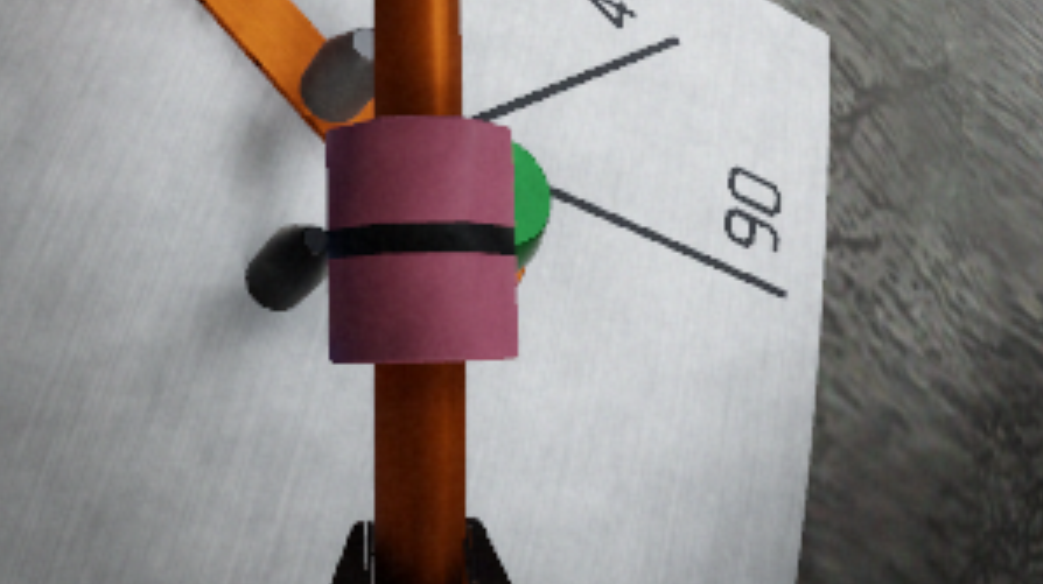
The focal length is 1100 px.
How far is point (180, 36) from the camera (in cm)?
21.3
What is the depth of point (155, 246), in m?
0.20
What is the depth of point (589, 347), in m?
0.22
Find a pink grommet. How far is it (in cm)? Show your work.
Pixel: (400, 302)
Opposite edges: (421, 116), (421, 362)
Apparent span = 362 − 116 = 246 px
Physical span ≈ 2.0 cm
Depth = focal length × physical span / apparent span = 1100 × 2.0 / 246 = 8.9 cm
